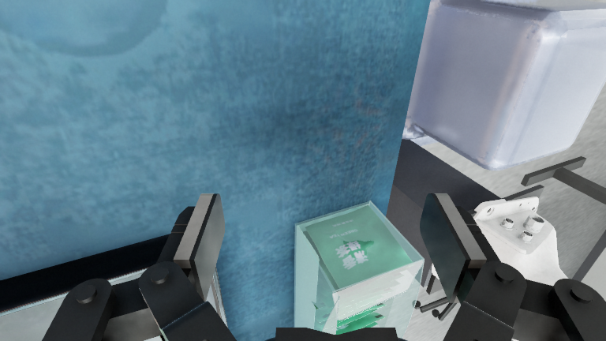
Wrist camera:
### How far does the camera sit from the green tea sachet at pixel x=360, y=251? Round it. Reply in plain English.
From the viewpoint of this photo, the green tea sachet at pixel x=360, y=251 is 0.32 metres away.

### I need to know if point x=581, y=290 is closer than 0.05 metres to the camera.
Nope.

